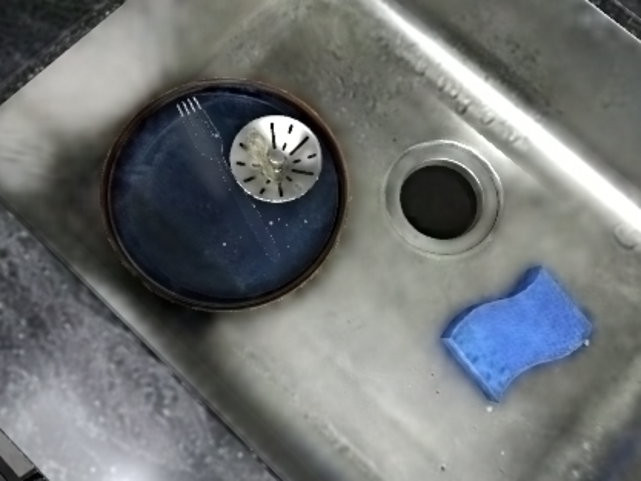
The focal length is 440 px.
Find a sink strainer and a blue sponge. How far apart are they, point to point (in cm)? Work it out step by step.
Sink strainer: at (295, 154), depth ~ 40.7 cm
Blue sponge: at (518, 331), depth ~ 38.9 cm
Offset in the image plane ~ 25.7 cm
Depth offset = 40.7 - 38.9 = 1.8 cm
Distance = sqrt(offset in the image plane**2 + depth offset**2) = sqrt(25.7**2 + 1.8**2) = 25.8 cm
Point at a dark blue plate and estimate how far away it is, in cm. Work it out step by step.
Location: (208, 266)
Edge pixels: (100, 195), (350, 195)
Apparent span = 350 - 100 = 250 px
Physical span ~ 22.4 cm
Distance from the camera = focal length * physical span / apparent span = 440 * 22.4 / 250 = 39.4 cm
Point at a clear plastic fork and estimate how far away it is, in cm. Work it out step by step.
Location: (252, 220)
Edge pixels: (214, 152), (265, 239)
Apparent span = sqrt((265 - 214)**2 + (239 - 152)**2) = 101 px
Physical span ~ 9.7 cm
Distance from the camera = focal length * physical span / apparent span = 440 * 9.7 / 101 = 42.3 cm
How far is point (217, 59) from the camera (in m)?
0.435
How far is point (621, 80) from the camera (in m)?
0.353
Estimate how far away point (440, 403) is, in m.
0.398
